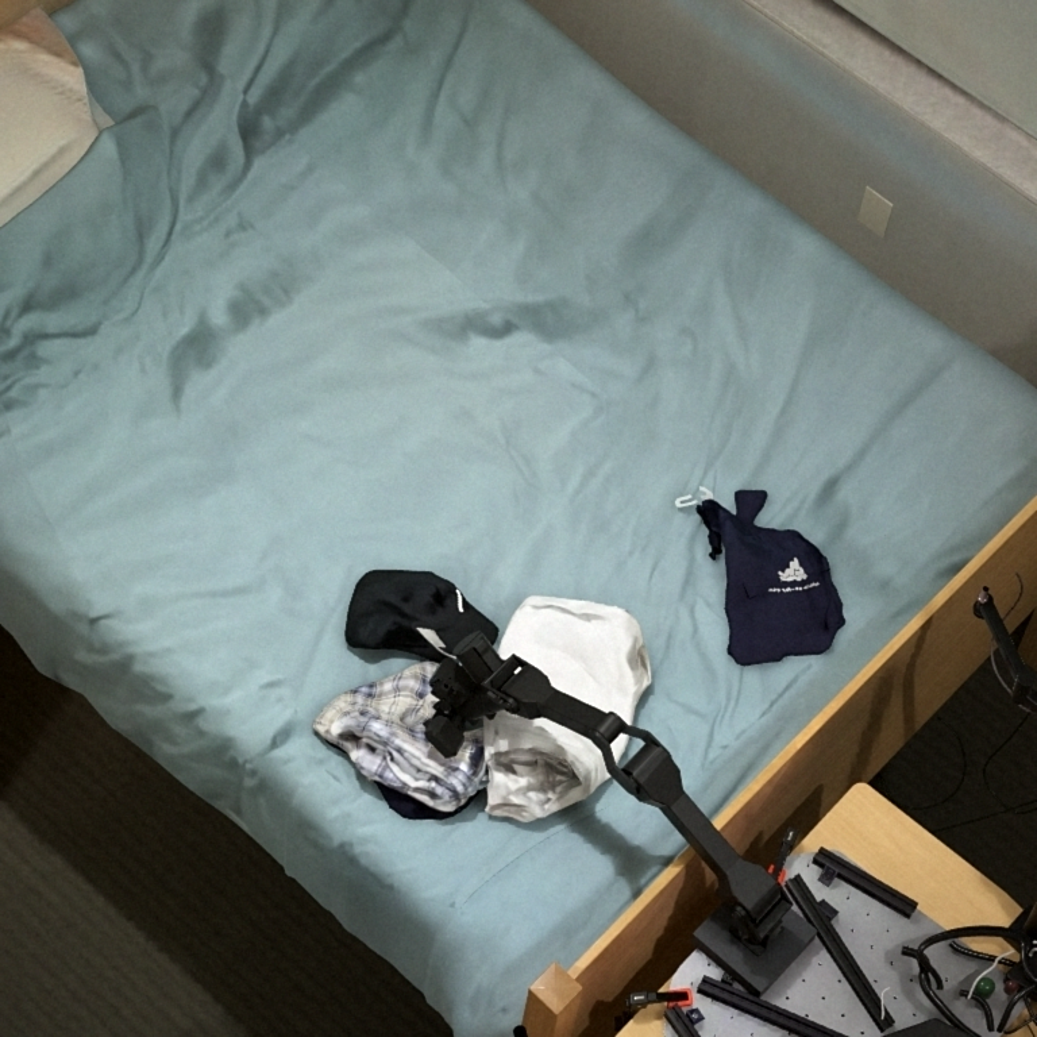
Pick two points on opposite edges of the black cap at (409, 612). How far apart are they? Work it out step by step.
Physical span ≈ 25.3 cm
Edges: (350, 602), (498, 627)
Apparent span = sqrt((498 - 350)^2 + (627 - 602)^2) = 150 px
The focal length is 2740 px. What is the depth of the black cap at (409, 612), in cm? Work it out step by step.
Distance = focal length * physical span / apparent span = 2740 * 25.3 / 150 = 462.1 cm
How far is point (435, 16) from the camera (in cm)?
526.6
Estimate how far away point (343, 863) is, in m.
4.496
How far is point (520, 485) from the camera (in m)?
4.784
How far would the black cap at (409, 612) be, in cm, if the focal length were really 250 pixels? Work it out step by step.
Distance = focal length * physical span / apparent span = 250 * 25.3 / 150 = 42.2 cm
